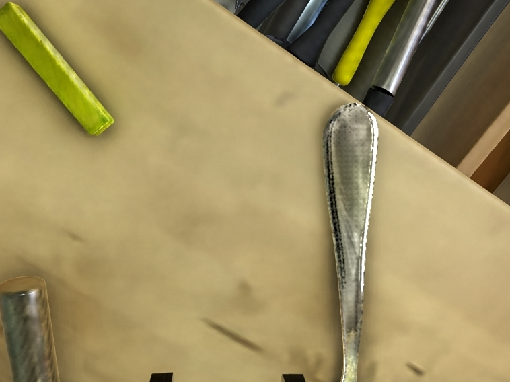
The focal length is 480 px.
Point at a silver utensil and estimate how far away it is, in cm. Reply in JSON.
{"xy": [352, 167], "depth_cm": 19.9}
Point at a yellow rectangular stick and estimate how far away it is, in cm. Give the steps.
Pixel: (16, 22)
Endpoints: (1, 7), (104, 129)
Apparent span = √((104 - 1)² + (129 - 7)²) = 160 px
Actual span ≈ 5.8 cm
Distance = focal length · actual span / apparent span = 480 · 5.8 / 160 = 17.4 cm
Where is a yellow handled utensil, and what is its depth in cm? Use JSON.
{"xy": [358, 49], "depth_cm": 34.4}
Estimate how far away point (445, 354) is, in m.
0.226
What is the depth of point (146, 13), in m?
0.186
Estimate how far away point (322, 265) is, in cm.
21.5
